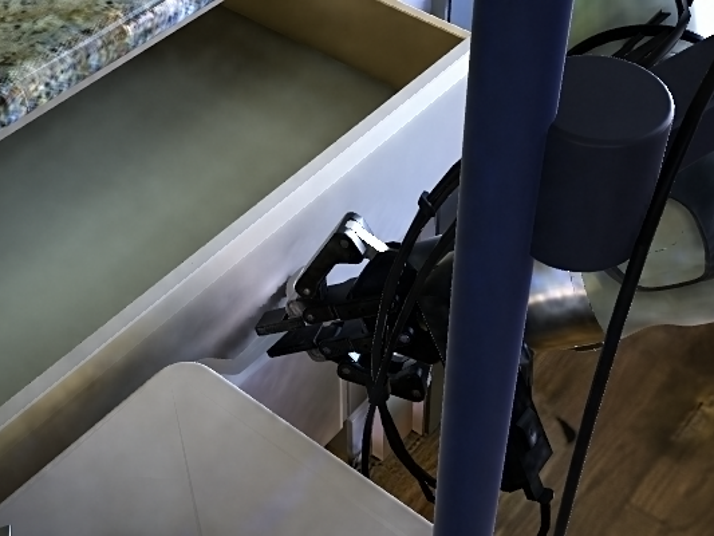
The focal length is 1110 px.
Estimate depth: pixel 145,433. Approximately 0.574 meters.
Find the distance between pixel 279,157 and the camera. Maybe 0.917 meters.
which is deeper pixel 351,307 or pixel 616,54 Pixel 351,307, I'd say.
